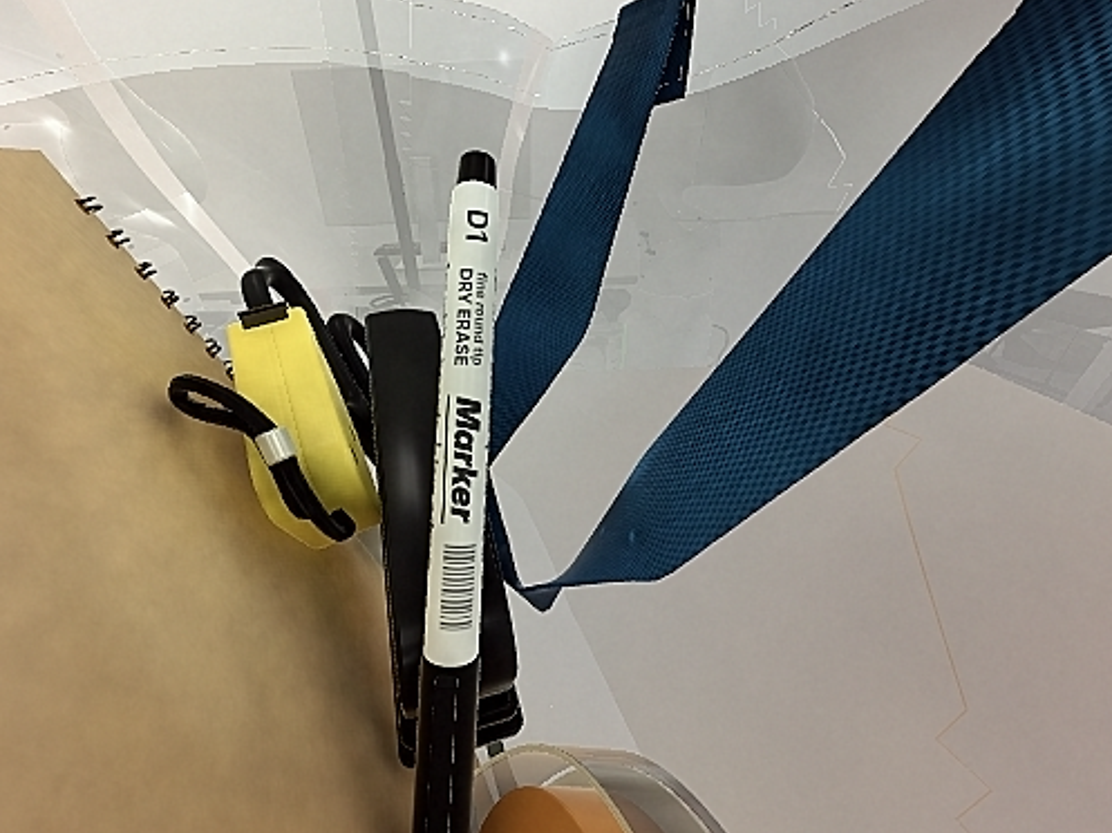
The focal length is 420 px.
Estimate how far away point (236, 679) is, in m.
0.06
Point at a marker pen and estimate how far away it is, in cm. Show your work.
Pixel: (450, 462)
Endpoints: (449, 667), (480, 150)
Apparent size = √((480 − 449)² + (667 − 150)²) = 518 px
True size ≈ 9.9 cm
Depth = focal length × true size ÷ apparent size = 420 × 9.9 ÷ 518 = 8.0 cm
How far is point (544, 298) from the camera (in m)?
0.16
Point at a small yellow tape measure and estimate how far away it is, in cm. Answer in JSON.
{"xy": [321, 484], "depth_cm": 8.9}
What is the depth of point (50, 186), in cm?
9.3
